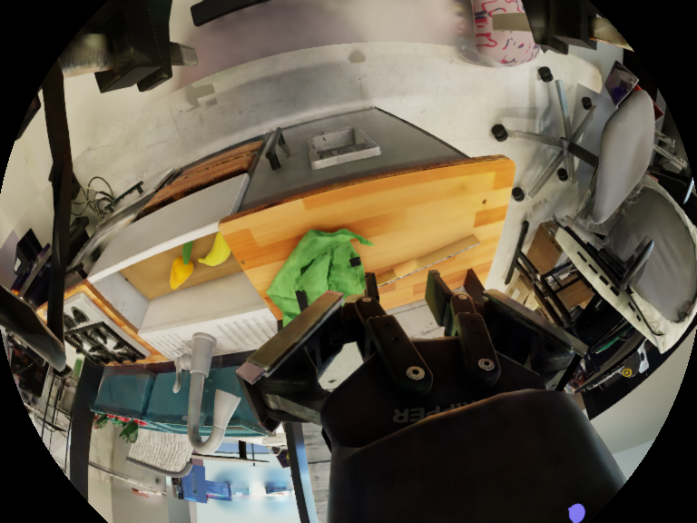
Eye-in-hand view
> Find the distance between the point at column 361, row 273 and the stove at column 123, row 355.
roughly 55.3 centimeters
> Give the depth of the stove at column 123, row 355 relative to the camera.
roughly 35.1 centimeters
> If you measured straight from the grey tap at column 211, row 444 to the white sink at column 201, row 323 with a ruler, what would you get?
roughly 20.8 centimeters
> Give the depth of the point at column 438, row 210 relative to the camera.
roughly 29.8 centimeters
